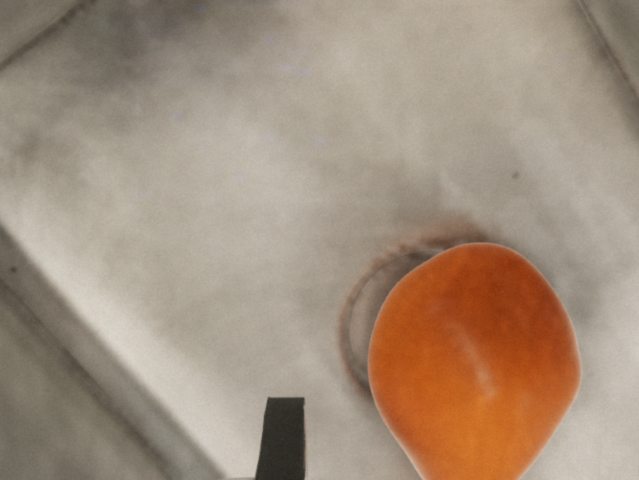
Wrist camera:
the orange toy at (435, 375) distance from lens: 17 cm.
depth to pixel (300, 211): 18 cm.
direct distance the orange toy at (435, 375)–pixel (309, 278): 4 cm.
pixel (286, 197) z-depth: 18 cm.
distance camera to pixel (415, 329): 17 cm.
pixel (22, 305) range from camera: 18 cm.
